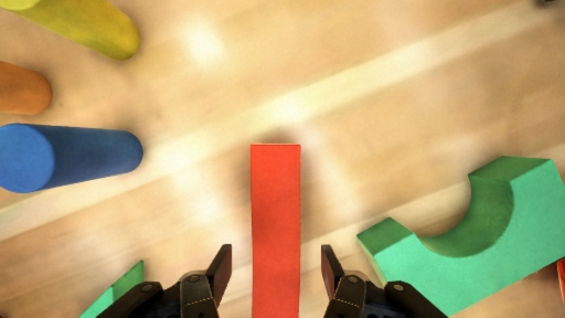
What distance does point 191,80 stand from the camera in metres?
0.19

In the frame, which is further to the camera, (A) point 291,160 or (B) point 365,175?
(B) point 365,175

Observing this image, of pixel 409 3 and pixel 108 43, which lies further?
pixel 409 3

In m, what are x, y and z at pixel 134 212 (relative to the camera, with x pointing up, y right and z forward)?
(-0.049, -0.135, 0.197)

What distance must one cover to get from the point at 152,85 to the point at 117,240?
0.14m

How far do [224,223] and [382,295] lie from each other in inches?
5.52

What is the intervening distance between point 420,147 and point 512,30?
125 millimetres

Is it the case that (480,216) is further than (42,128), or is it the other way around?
(480,216)

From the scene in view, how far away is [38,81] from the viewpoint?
6.94 inches

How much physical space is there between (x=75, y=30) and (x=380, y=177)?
247mm

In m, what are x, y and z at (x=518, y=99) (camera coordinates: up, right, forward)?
(0.052, 0.209, 0.192)

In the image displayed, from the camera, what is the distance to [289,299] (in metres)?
0.17

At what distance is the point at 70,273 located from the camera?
0.661 ft

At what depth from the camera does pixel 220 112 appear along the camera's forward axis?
0.624 ft

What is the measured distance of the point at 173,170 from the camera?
0.19 metres

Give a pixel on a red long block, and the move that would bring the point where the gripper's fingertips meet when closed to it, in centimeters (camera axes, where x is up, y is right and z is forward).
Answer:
(281, 223), offset (2.0, 0.4, 0.7)

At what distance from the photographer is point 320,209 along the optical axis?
0.20 m

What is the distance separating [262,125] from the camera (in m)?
0.19

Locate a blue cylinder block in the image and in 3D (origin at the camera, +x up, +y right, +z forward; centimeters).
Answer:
(27, 159), at (0.0, -13.7, 11.6)
